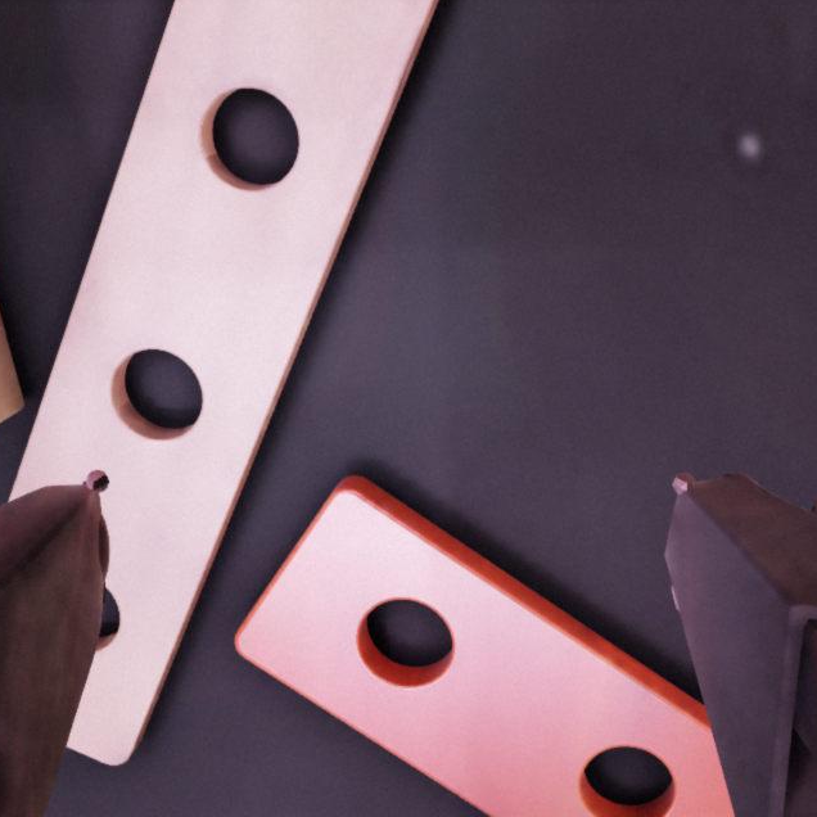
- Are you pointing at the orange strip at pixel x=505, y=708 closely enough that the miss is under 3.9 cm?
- nope
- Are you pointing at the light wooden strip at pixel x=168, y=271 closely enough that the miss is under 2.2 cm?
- nope
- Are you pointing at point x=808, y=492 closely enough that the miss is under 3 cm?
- nope
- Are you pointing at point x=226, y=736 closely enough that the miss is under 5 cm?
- nope
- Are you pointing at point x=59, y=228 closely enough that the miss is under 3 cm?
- nope
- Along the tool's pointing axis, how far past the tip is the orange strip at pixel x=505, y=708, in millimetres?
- It's 33 mm.
